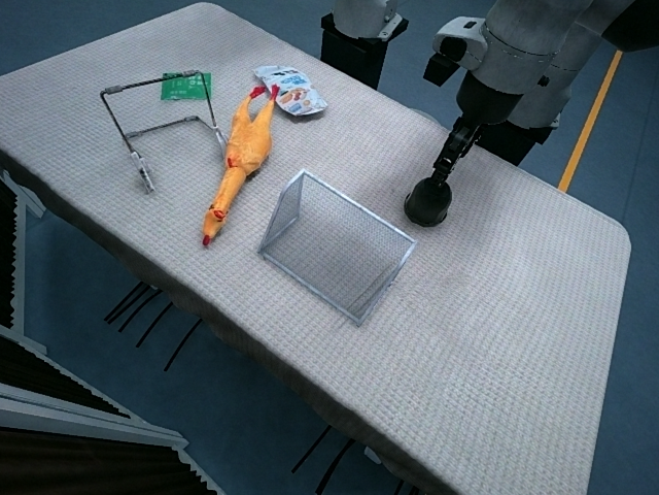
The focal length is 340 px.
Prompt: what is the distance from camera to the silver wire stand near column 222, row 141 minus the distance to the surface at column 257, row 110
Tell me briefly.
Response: Something like -11.7 centimeters.

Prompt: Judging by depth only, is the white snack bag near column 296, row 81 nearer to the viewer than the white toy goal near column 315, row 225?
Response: no

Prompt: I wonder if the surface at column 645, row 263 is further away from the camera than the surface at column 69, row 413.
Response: yes

